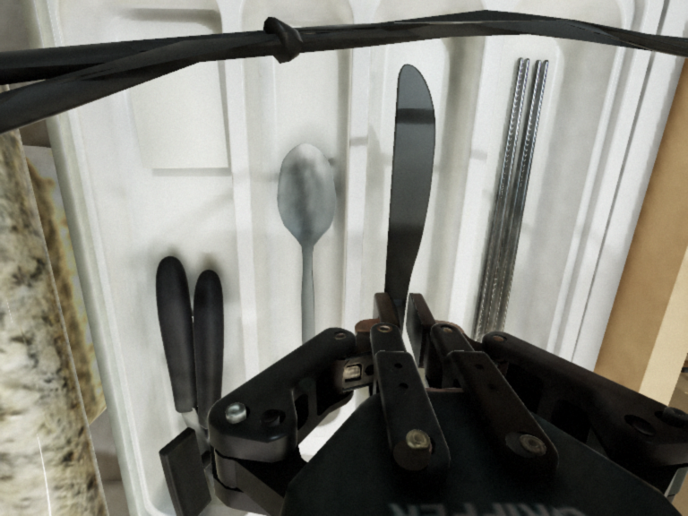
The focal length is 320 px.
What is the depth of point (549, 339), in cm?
20.4
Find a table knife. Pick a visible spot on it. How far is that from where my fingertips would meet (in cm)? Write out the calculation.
Where the fingertips would meet: pixel (394, 309), depth ≈ 17.2 cm
Table knife: pixel (416, 162), depth ≈ 14.7 cm
Forward = object depth − fingertip depth = 14.7 − 17.2 = -2.5 cm
Right of the fingertips ≈ 0.6 cm
Down from the fingertips ≈ -7.2 cm
Distance = √(forward² + right² + down²) = √((-2.5)² + 0.6² + (-7.2)²) = 7.6 cm
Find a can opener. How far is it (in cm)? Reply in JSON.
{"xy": [195, 344], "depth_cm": 22.4}
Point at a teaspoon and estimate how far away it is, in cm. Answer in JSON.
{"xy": [311, 167], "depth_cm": 20.1}
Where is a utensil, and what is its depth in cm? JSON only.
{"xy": [515, 193], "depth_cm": 20.6}
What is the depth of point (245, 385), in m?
0.091
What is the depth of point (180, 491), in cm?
22.5
